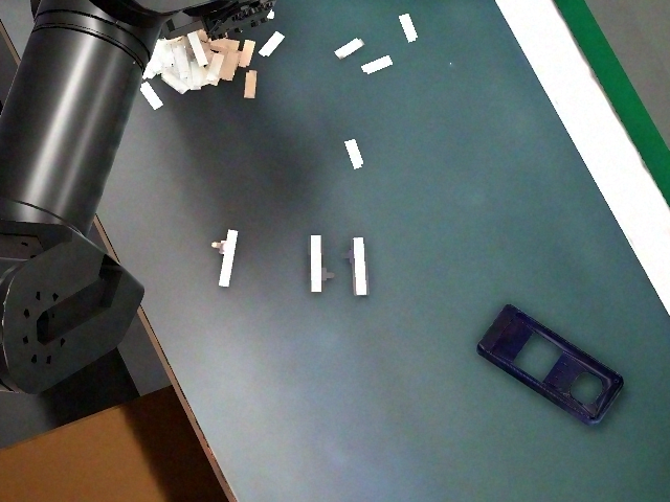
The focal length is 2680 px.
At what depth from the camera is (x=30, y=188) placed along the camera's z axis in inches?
62.98

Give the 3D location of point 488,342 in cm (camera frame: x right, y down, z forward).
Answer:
(11.0, 6.6, 193.0)

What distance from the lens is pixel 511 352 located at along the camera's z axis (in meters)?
1.933

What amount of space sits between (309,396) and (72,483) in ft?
0.836

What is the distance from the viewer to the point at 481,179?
6.528 ft

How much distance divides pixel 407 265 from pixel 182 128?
198 mm

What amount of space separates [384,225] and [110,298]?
0.424 meters

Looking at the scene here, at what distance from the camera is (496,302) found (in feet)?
6.409

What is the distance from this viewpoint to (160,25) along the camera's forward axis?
168.0 cm

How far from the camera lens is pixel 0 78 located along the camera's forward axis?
2797 mm

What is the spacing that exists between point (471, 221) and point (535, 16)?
17.7 cm

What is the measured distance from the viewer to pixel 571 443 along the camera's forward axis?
1.915 meters

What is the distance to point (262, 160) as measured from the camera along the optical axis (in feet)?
6.524

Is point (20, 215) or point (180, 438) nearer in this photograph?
point (20, 215)

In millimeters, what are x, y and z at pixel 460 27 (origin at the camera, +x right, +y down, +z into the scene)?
(95, -170, 2036)

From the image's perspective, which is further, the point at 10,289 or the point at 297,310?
the point at 297,310

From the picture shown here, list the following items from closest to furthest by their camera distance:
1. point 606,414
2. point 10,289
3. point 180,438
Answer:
point 10,289 < point 606,414 < point 180,438
